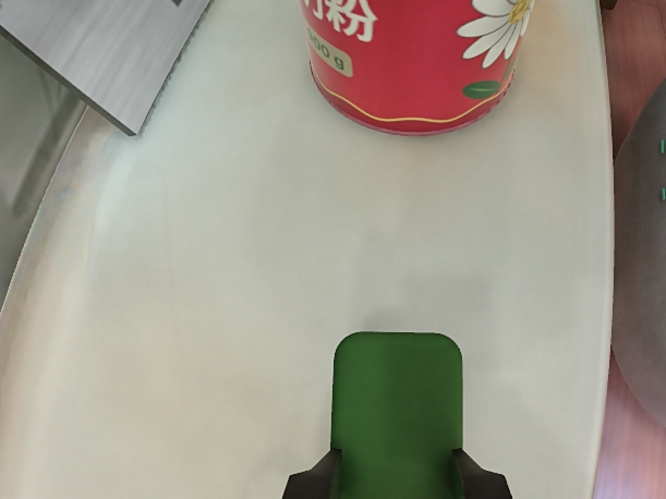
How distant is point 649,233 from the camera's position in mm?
464

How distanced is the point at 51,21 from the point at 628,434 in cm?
77.6

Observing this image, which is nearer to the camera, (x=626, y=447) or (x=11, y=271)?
(x=11, y=271)

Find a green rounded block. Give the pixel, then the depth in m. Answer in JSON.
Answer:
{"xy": [391, 476], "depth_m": 0.148}

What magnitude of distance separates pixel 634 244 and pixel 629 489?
0.359 metres

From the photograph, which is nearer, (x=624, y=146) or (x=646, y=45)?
(x=624, y=146)

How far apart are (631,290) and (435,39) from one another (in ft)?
1.434

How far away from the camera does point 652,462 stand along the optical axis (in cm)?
56.2

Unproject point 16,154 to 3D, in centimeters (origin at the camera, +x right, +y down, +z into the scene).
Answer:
(-23.7, -6.6, 31.6)

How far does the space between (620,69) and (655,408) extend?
0.644 metres

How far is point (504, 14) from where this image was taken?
19.4 cm

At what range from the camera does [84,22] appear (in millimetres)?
249

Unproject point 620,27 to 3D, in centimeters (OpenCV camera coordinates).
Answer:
(58.5, -45.8, 83.3)

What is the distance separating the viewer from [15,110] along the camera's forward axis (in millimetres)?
304

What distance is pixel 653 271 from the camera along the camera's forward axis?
1.468 feet

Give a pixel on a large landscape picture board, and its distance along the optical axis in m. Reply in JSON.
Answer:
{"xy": [117, 5], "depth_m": 0.265}

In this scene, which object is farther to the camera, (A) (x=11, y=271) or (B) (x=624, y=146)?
(B) (x=624, y=146)

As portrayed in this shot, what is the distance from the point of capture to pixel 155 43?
0.294m

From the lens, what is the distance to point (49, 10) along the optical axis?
228 millimetres
